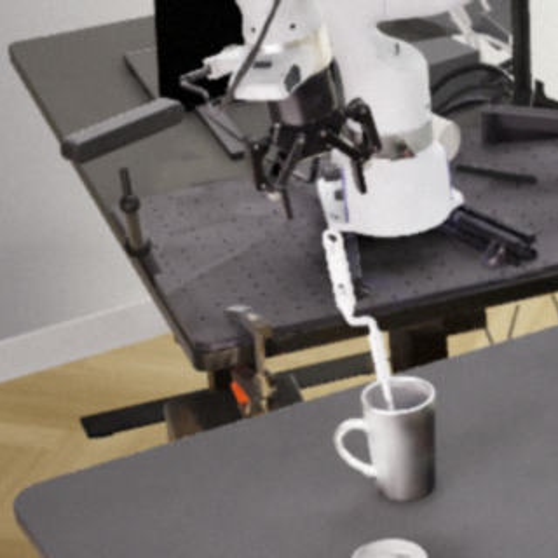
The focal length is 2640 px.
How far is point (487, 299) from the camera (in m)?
3.414
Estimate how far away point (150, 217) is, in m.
3.693
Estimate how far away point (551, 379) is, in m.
3.269
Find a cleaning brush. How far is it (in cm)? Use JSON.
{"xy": [335, 265], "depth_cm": 293.8}
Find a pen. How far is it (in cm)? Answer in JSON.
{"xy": [530, 180], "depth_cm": 366.7}
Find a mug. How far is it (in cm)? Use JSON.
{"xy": [393, 436], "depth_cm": 299.9}
